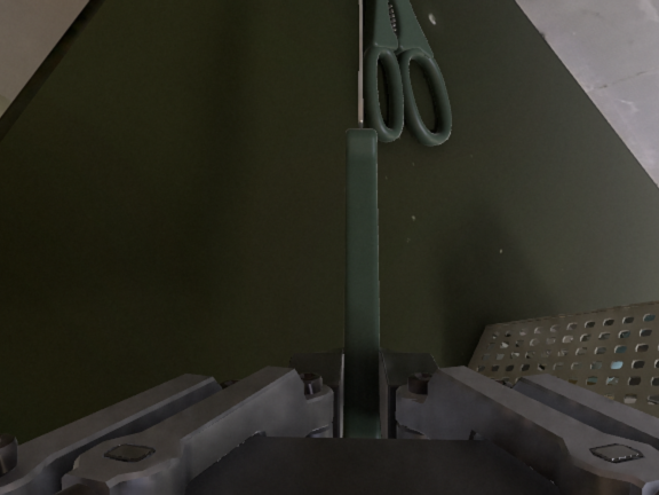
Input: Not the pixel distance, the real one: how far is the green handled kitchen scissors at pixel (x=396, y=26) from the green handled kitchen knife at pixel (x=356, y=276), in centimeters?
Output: 22.5 centimeters
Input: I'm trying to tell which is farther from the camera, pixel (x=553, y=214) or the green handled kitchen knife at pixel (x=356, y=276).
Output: pixel (x=553, y=214)
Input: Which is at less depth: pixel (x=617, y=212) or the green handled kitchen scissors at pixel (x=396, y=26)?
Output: the green handled kitchen scissors at pixel (x=396, y=26)
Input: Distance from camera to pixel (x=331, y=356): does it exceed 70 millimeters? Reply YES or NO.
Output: YES
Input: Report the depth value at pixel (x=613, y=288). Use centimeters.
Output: 47.3 centimeters
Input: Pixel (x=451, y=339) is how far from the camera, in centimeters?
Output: 32.6 centimeters
